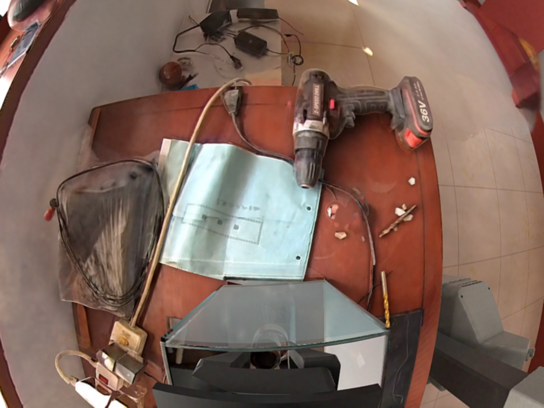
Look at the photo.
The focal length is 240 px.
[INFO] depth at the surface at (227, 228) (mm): 332
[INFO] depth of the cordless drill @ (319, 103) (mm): 305
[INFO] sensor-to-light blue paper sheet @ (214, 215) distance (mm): 330
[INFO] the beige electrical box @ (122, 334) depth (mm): 283
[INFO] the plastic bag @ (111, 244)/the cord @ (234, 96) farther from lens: cord
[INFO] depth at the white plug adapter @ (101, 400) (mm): 204
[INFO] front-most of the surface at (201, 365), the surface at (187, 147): surface at (201, 365)
